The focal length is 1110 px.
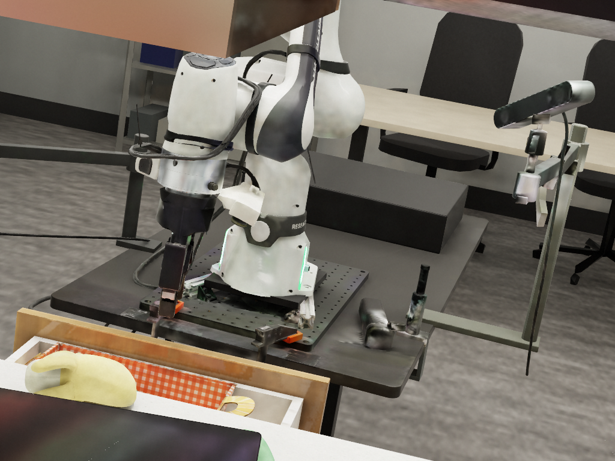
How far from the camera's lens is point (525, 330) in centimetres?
198.8

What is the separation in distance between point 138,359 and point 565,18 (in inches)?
44.12

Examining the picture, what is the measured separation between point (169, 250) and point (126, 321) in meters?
0.424

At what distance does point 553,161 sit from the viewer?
63.27 inches

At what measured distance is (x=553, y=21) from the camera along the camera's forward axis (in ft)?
1.765

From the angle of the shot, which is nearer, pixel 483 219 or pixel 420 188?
pixel 420 188

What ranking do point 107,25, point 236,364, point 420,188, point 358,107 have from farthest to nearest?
point 420,188, point 358,107, point 236,364, point 107,25

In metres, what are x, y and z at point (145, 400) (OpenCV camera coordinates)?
(-0.187, 0.196, 1.280)

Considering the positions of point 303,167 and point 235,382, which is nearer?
point 235,382

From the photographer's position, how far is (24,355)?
1508mm

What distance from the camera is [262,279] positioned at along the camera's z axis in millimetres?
1883

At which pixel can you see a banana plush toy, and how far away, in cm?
(56,374), 121.2 cm

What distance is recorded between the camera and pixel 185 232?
1.457 metres

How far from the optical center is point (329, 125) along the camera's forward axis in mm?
1794

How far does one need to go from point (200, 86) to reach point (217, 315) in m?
0.546

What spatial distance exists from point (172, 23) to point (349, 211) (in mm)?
1965

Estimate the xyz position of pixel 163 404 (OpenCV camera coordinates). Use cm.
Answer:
(-16.6, 20.1, 127.6)

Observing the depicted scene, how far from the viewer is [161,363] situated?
5.060ft
